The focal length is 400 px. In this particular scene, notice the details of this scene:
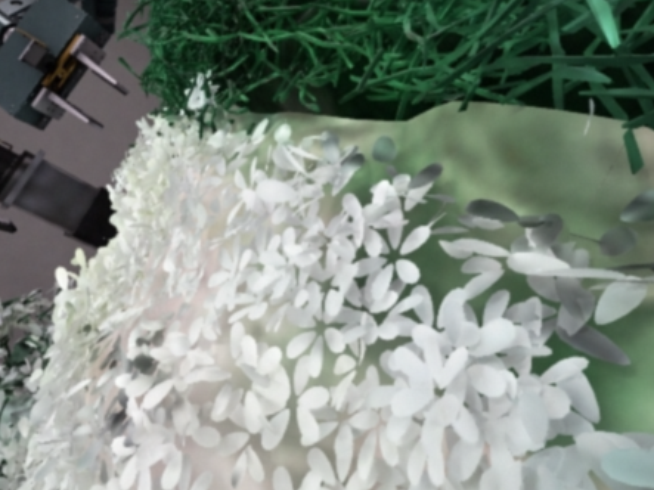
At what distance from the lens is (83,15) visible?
0.43 metres

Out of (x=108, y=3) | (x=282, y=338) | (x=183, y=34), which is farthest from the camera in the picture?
(x=108, y=3)

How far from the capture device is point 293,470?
144 mm

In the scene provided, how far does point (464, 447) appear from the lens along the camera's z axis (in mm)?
104

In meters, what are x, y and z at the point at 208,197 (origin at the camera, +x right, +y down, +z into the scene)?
(-0.062, -0.026, 0.204)

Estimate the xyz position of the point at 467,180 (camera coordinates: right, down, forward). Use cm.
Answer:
(4.5, -2.1, 13.4)

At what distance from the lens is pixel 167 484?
12.8 cm

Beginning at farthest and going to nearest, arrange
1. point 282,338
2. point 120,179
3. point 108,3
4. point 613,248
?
point 108,3
point 120,179
point 282,338
point 613,248

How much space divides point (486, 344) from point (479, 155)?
0.189ft

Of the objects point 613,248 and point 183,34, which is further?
point 183,34

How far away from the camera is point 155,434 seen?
0.461ft

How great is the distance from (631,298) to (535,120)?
0.05 m

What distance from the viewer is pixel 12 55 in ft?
1.45

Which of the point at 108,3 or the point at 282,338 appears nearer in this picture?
the point at 282,338

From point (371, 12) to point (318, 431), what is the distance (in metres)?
0.18

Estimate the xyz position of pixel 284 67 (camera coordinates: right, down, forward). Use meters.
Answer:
(-0.032, -0.131, 0.284)

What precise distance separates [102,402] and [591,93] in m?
0.19

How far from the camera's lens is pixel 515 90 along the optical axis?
0.367 ft

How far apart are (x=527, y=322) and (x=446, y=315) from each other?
2.0 cm

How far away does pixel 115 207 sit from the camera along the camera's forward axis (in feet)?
1.35

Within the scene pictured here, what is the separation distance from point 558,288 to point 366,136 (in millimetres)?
95

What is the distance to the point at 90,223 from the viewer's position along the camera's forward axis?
0.93m

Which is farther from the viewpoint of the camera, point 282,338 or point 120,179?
point 120,179
